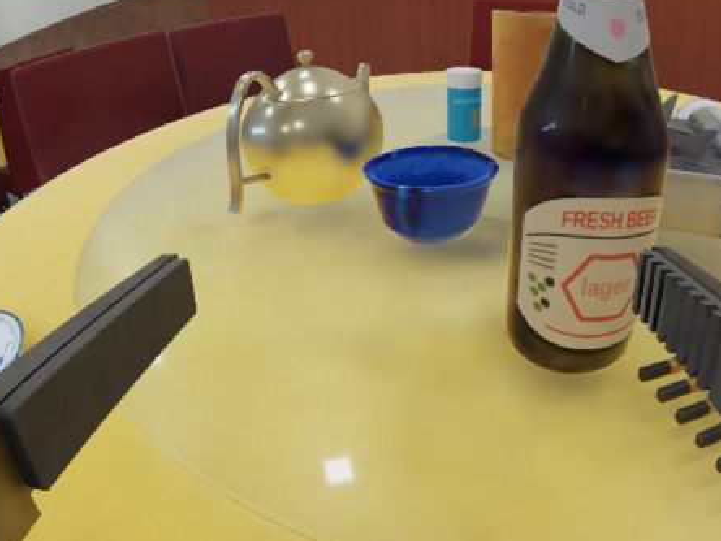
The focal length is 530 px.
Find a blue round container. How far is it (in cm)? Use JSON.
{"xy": [445, 212], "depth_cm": 36.1}
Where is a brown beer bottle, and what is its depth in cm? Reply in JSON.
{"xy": [565, 142], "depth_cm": 20.1}
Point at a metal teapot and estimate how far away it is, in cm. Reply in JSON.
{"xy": [312, 163], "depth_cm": 41.2}
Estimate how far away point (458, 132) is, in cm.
60.1
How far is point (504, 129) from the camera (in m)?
0.545
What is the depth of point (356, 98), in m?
0.423
